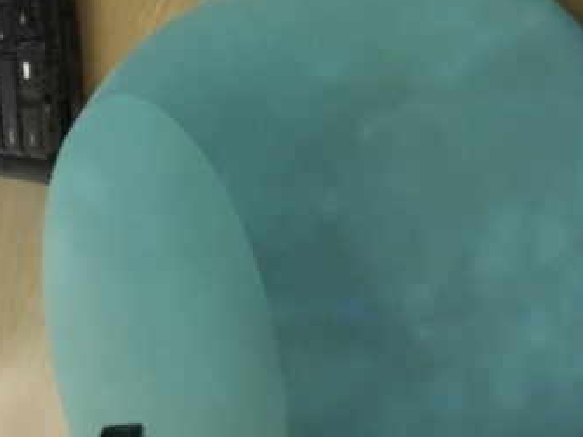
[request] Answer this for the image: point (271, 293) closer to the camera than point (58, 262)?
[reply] Yes
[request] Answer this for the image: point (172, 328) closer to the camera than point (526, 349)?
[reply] No
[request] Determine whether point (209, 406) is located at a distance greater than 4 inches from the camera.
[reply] Yes
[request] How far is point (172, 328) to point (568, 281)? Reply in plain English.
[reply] As the crow flies, point (172, 328) to point (568, 281) is 2.9 inches.
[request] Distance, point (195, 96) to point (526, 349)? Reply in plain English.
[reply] The distance separating point (195, 96) and point (526, 349) is roughly 2.9 inches.
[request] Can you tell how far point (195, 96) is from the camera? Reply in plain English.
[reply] The distance from the camera to point (195, 96) is 6.7 inches.
